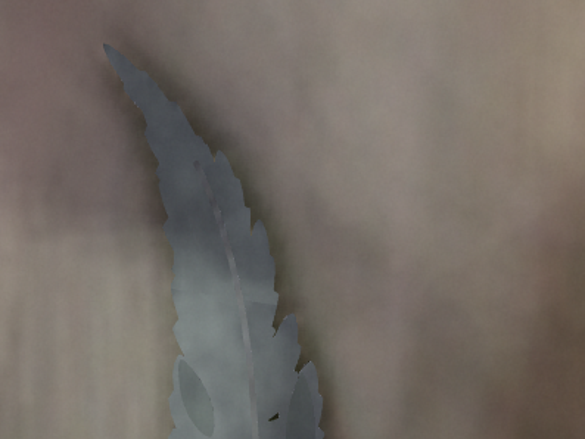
* **the point at column 442, row 239 distance to camera:** 10.6 centimetres.
* **sensor-to-point at column 323, row 83 distance:** 10.7 centimetres.
* **measured depth of the point at column 375, row 236:** 10.6 centimetres.
